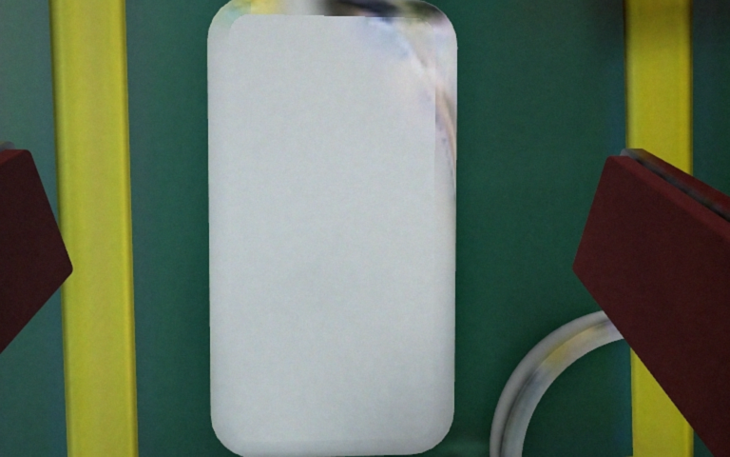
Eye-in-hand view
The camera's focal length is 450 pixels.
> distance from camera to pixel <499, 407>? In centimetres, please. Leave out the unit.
14.2
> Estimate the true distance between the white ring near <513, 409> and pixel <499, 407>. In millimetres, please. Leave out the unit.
8
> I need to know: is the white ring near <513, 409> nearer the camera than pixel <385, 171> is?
No.
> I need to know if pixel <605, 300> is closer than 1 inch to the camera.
No.
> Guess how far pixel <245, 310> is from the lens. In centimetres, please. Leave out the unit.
10.9
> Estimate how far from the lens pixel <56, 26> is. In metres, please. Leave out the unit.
0.134
